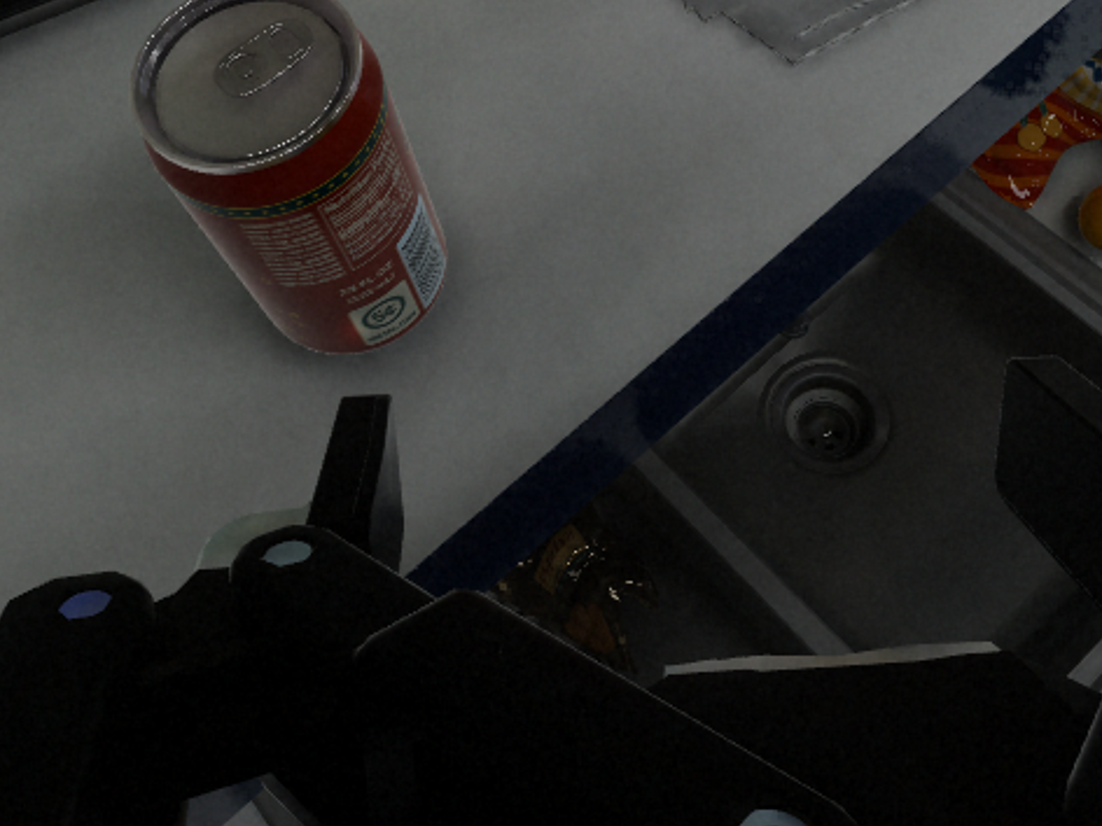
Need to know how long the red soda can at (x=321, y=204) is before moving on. 0.107 metres
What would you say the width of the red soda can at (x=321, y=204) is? 0.056 metres
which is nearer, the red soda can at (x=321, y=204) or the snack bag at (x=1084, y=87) The red soda can
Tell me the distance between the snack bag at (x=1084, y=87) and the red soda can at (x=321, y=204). 0.960 metres
